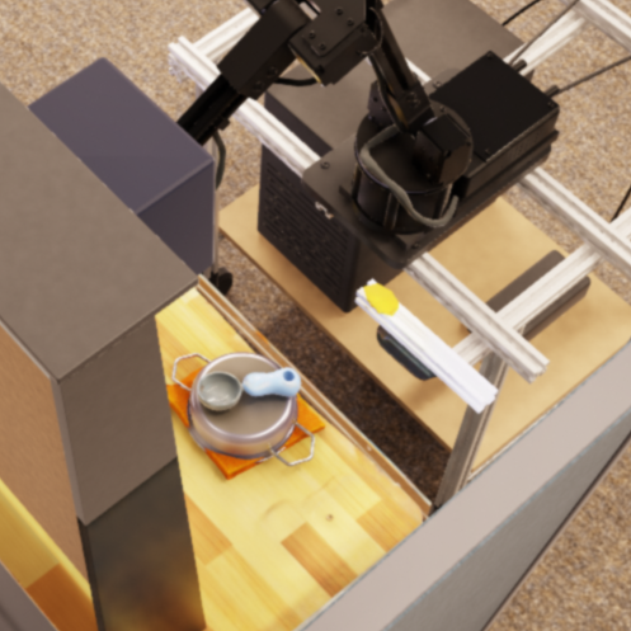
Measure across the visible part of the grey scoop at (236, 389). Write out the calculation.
Real size ≈ 8.5 cm
Endpoints: (196, 392), (300, 386)
Size in pixels = √((300 − 196)² + (392 − 386)²) = 104 px
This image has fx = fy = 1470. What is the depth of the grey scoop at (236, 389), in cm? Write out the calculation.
Distance = focal length × real size / size in pixels = 1470 × 8.5 / 104 = 120.1 cm
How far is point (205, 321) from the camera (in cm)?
130.4
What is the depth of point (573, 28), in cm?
147.2
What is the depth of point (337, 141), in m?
1.50
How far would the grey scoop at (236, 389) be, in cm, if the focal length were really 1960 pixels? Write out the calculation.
Distance = focal length × real size / size in pixels = 1960 × 8.5 / 104 = 160.2 cm
